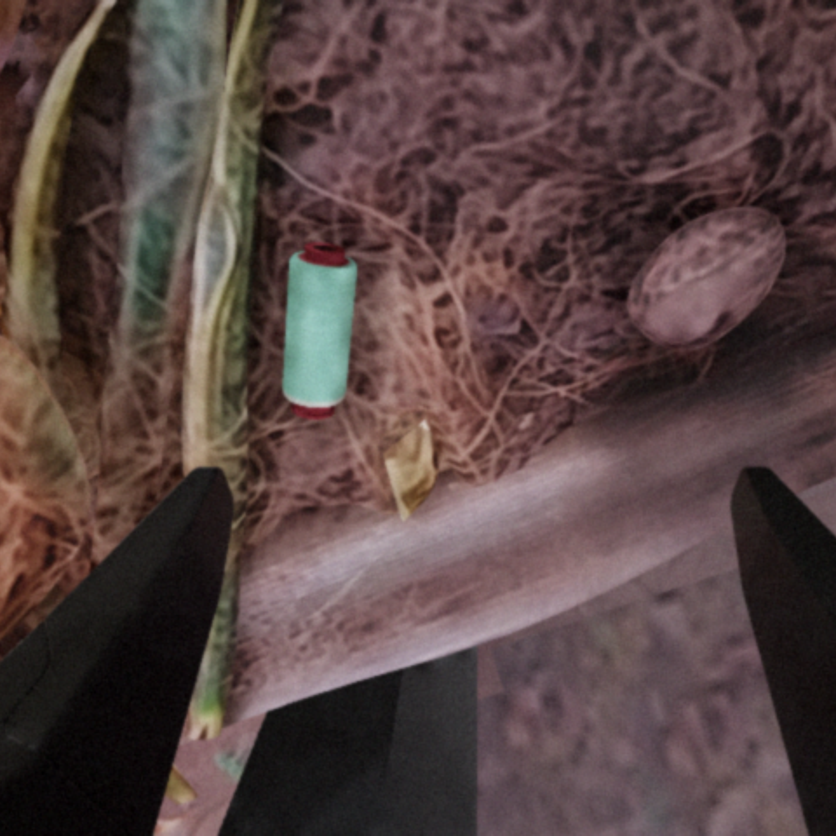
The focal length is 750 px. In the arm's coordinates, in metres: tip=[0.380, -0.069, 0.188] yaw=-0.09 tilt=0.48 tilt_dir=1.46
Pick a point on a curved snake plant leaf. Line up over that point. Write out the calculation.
Curved snake plant leaf: pixel (33, 323)
Spot straight below the gripper: (480, 349)
Gap right in the image ≈ -0.129 m
Gap up in the image ≈ 0.010 m
Image right, in the arm's axes = (cos(yaw), sin(yaw)) = (cos(-0.09), sin(-0.09)) = (0.996, -0.090)
Image up, in the arm's axes = (-sin(yaw), cos(yaw)) = (0.090, 0.996)
Move = gap right * image right + gap up * image up = -0.129 * (0.996, -0.090) + 0.010 * (0.090, 0.996) = (-0.128, 0.022) m
New position = tip + move = (0.380, -0.069) + (-0.128, 0.022) = (0.252, -0.047) m
Length of the move = sqrt((-0.128)^2 + 0.022^2) = 0.130 m
Already lined up (within 0.02 m)? 0.130 >= 0.02, so no
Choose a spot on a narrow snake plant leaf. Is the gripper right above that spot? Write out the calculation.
Narrow snake plant leaf: pixel (239, 126)
Spot straight below the gripper: (480, 349)
Gap right in the image ≈ -0.067 m
Gap up in the image ≈ 0.065 m
Image right, in the arm's axes = (cos(yaw), sin(yaw)) = (cos(-0.09), sin(-0.09)) = (0.996, -0.090)
Image up, in the arm's axes = (-sin(yaw), cos(yaw)) = (0.090, 0.996)
Move = gap right * image right + gap up * image up = -0.067 * (0.996, -0.090) + 0.065 * (0.090, 0.996) = (-0.061, 0.071) m
New position = tip + move = (0.380, -0.069) + (-0.061, 0.071) = (0.319, 0.002) m
Length of the move = sqrt((-0.061)^2 + 0.071^2) = 0.094 m
Lined up (within 0.02 m)? 0.094 >= 0.02, so no
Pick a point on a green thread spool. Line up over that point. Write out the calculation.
Green thread spool: pixel (309, 289)
Spot straight below the gripper: (480, 349)
Gap right in the image ≈ -0.050 m
Gap up in the image ≈ 0.020 m
Image right, in the arm's axes = (cos(yaw), sin(yaw)) = (cos(-0.09), sin(-0.09)) = (0.996, -0.090)
Image up, in the arm's axes = (-sin(yaw), cos(yaw)) = (0.090, 0.996)
Move = gap right * image right + gap up * image up = -0.050 * (0.996, -0.090) + 0.020 * (0.090, 0.996) = (-0.048, 0.024) m
New position = tip + move = (0.380, -0.069) + (-0.048, 0.024) = (0.332, -0.045) m
Length of the move = sqrt((-0.048)^2 + 0.024^2) = 0.054 m
Already lined up (within 0.02 m)? 0.054 >= 0.02, so no
